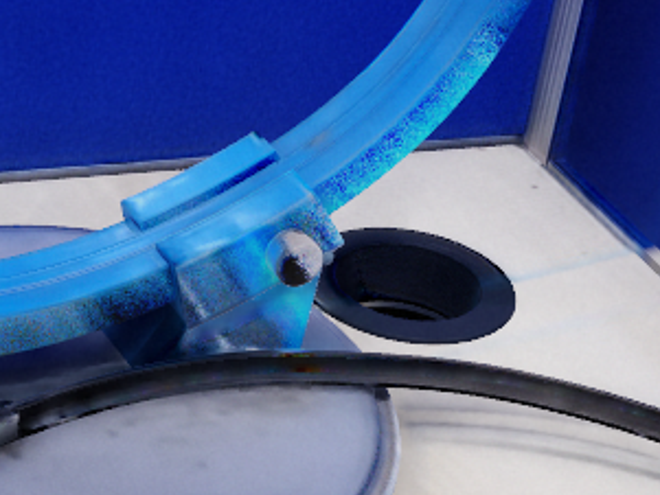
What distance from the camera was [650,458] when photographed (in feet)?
1.921

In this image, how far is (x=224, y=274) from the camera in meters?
0.537

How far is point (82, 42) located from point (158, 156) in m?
0.056

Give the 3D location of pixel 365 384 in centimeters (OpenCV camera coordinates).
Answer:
(1.0, 4.0, 56.4)

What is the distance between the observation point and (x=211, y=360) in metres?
0.546

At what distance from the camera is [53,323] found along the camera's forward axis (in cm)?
52.4

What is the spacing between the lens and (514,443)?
0.583m

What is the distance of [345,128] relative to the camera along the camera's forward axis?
55.4 cm

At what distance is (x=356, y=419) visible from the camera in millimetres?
552

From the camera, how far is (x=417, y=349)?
0.623 metres

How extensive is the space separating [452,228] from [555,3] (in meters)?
0.105

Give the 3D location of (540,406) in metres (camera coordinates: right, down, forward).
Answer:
(0.062, 0.047, 0.573)

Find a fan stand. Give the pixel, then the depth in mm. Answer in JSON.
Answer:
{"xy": [183, 274], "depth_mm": 530}
